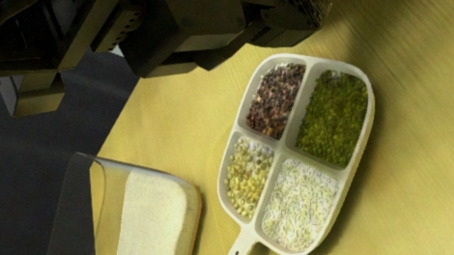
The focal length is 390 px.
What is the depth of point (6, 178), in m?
1.09
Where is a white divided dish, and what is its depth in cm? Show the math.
Pixel: (318, 65)
Endpoints: (262, 243), (325, 59)
Size in the image = sqrt((325 - 262)^2 + (243 - 59)^2) = 194 px
True size: about 16.5 cm
Distance = focal length * true size / size in the image = 390 * 16.5 / 194 = 33.2 cm
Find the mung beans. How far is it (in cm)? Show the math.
Pixel: (302, 140)
Endpoints: (303, 151), (315, 113)
Size in the image = sqrt((315 - 303)^2 + (151 - 113)^2) = 40 px
True size: about 3.3 cm
Distance = focal length * true size / size in the image = 390 * 3.3 / 40 = 32.2 cm
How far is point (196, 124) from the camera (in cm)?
49.9
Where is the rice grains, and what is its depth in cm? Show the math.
Pixel: (274, 212)
Endpoints: (265, 234), (281, 198)
Size in the image = sqrt((281 - 265)^2 + (234 - 198)^2) = 39 px
True size: about 3.6 cm
Distance = focal length * true size / size in the image = 390 * 3.6 / 39 = 36.0 cm
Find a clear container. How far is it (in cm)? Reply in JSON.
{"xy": [146, 232], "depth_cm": 40.2}
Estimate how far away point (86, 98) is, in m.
1.51
